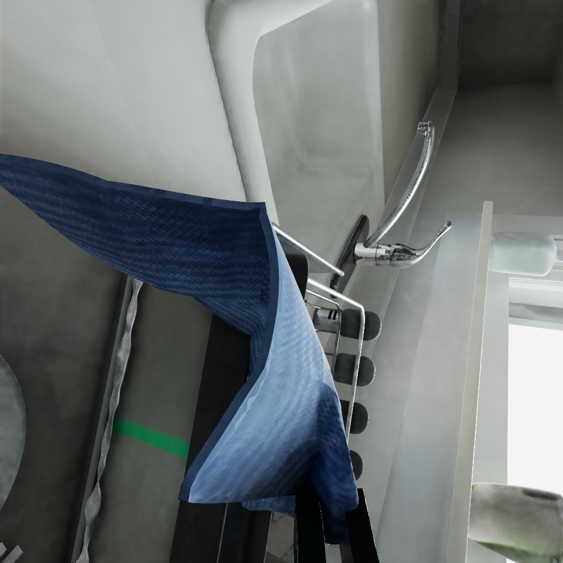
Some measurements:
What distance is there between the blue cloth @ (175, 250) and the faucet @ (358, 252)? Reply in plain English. The faucet @ (358, 252) lies at a distance from the blue cloth @ (175, 250) of about 0.724 meters.
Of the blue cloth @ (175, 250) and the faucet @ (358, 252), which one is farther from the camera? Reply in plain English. Of the two, the faucet @ (358, 252) and the blue cloth @ (175, 250), the farther is the faucet.
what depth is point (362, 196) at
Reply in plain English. Measured from the camera, point (362, 196) is 0.942 meters away.
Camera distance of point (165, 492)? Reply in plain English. Point (165, 492) appears at a camera distance of 0.252 meters.
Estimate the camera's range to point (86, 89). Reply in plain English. Along the camera's viewing axis, point (86, 89) is 0.281 meters out.
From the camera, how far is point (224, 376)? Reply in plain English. The distance between the lens and point (224, 376) is 0.242 meters.
